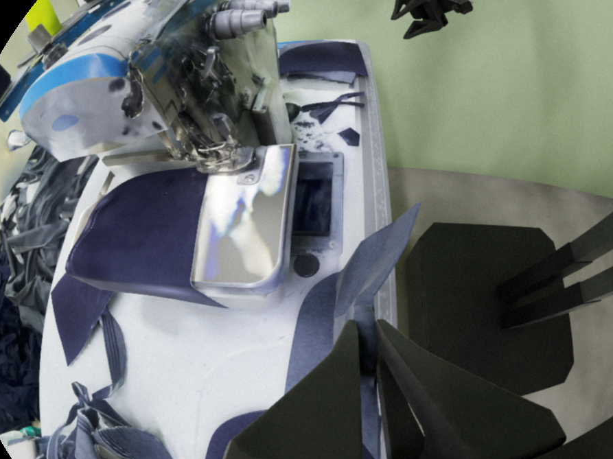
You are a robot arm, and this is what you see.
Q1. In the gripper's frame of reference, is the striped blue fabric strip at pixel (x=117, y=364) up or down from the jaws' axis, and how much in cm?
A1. down 13

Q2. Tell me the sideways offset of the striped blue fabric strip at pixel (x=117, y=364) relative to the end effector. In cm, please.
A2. left 26

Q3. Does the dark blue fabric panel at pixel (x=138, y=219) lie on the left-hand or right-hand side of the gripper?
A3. left

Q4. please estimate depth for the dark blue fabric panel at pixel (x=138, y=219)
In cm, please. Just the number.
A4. 17

